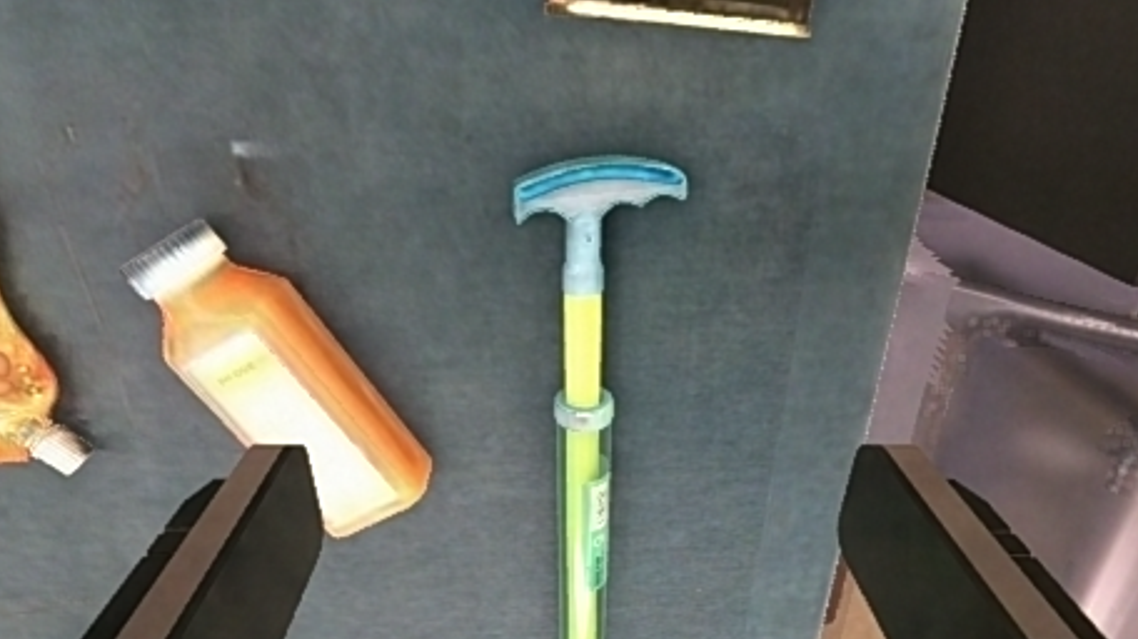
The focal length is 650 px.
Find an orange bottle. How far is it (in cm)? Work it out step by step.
Location: (215, 348)
Endpoints: (186, 277), (401, 510)
Size in pixels = sqrt((401 - 186)**2 + (510 - 277)**2) = 317 px
True size ~ 14.6 cm
Depth = focal length * true size / size in pixels = 650 * 14.6 / 317 = 29.9 cm
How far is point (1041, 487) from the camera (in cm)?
41.1
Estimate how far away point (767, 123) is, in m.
0.280
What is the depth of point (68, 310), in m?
0.321
